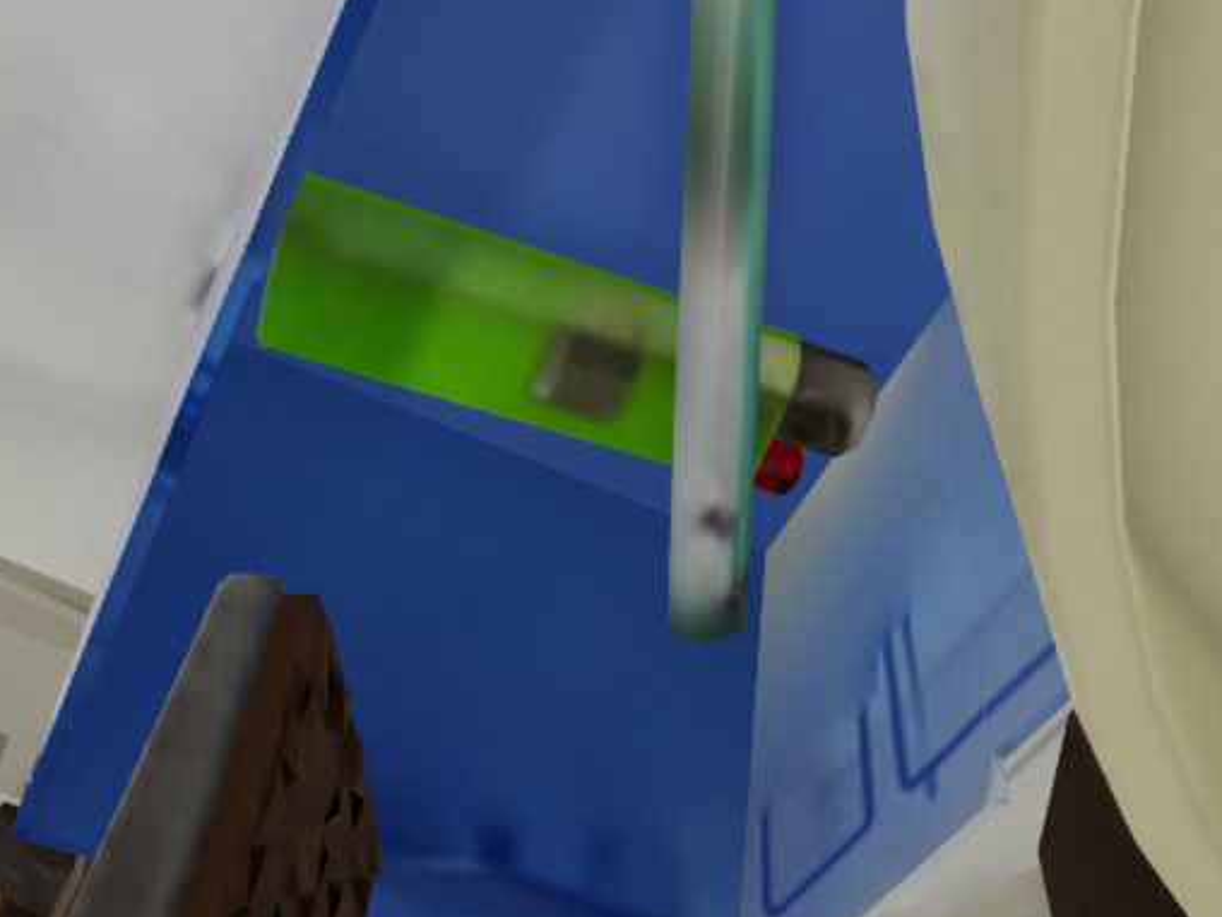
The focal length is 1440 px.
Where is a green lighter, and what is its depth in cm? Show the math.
Location: (515, 326)
Opposite edges: (458, 404), (507, 238)
Size in pixels = sqrt((507 - 458)^2 + (404 - 238)^2) = 173 px
Physical size: about 2.4 cm
Distance from the camera = focal length * physical size / size in pixels = 1440 * 2.4 / 173 = 20.0 cm
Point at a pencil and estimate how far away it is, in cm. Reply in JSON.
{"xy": [706, 593], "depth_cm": 19.9}
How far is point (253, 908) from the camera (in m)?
0.076
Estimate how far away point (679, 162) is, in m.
0.189
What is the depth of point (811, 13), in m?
0.177
